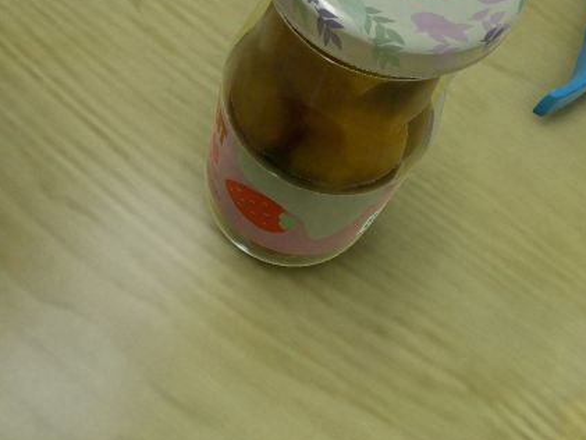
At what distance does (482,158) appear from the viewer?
0.289 metres

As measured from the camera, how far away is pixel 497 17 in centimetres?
14.5

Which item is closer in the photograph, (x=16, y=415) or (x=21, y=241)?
(x=16, y=415)

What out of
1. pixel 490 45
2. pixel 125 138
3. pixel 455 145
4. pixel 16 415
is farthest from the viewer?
pixel 455 145

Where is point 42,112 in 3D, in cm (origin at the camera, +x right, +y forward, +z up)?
(-9.1, 25.8, 3.9)

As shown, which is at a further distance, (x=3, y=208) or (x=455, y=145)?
(x=455, y=145)

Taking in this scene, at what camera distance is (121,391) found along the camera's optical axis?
22.5cm

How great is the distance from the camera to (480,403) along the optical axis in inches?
9.76

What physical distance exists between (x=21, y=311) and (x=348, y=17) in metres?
0.150

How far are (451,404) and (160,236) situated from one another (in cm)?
11.5

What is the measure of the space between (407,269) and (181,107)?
0.103 m

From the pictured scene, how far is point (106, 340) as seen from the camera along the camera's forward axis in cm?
23.0

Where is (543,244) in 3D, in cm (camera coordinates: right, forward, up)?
(9.6, 27.9, -0.9)

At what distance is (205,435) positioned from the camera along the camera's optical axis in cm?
22.5

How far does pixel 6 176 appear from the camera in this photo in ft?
0.805

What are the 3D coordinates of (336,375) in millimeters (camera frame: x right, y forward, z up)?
(14, 241, -52)

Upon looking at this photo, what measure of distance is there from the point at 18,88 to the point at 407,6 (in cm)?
17.0

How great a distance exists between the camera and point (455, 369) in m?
0.251

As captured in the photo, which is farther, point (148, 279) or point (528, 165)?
point (528, 165)

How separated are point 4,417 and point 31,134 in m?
0.099

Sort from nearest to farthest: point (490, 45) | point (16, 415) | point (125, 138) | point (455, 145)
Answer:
point (490, 45), point (16, 415), point (125, 138), point (455, 145)

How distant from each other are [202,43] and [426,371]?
151 millimetres

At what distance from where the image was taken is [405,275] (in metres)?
0.262
